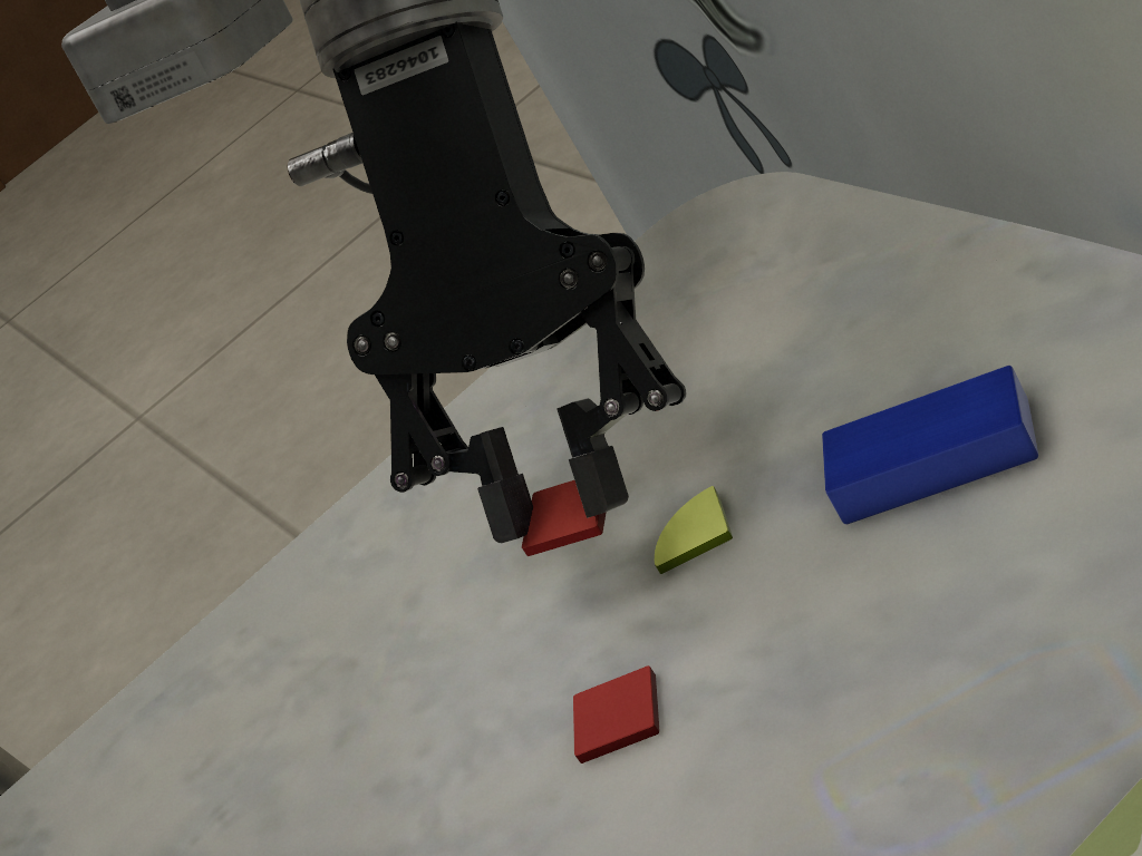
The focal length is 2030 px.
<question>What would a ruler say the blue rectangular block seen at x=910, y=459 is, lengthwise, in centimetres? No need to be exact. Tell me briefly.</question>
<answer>Best guess, 6 centimetres.</answer>
